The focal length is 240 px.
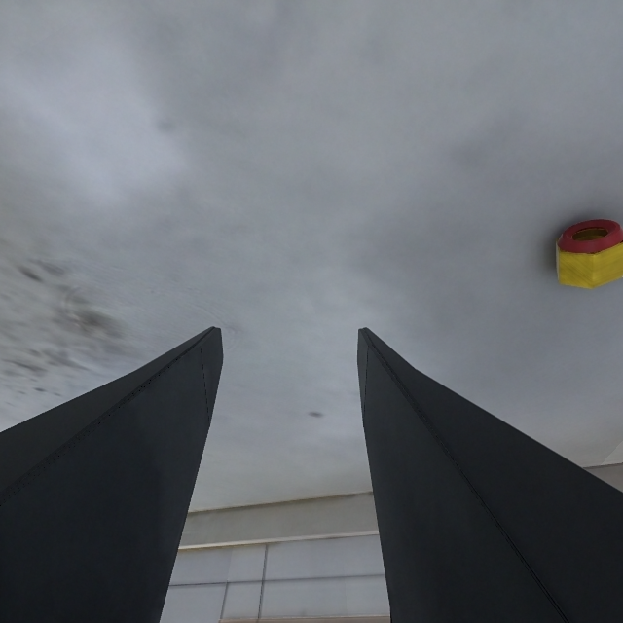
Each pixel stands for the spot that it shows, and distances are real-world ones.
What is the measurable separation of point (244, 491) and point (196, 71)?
43.9 centimetres

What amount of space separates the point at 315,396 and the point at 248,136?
0.617ft

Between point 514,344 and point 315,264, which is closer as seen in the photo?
point 315,264

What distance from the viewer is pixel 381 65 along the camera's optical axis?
0.296ft

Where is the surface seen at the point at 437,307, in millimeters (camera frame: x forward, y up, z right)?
(156, 3, 81)

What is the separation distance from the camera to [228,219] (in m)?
0.123

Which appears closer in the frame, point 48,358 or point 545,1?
point 545,1

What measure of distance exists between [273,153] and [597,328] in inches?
9.32

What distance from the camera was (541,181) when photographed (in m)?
0.113

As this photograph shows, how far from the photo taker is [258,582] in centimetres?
33.2

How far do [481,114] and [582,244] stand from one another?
77 mm

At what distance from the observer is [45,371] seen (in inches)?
7.57

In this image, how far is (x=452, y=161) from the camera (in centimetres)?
10.8

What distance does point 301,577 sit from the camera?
0.322 metres

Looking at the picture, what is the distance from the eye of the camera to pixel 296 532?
1.133 ft

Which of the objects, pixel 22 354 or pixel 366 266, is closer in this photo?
pixel 366 266

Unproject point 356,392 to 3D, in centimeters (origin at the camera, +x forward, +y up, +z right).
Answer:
(21.1, -7.0, 3.9)

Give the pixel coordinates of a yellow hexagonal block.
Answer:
(577, 245)
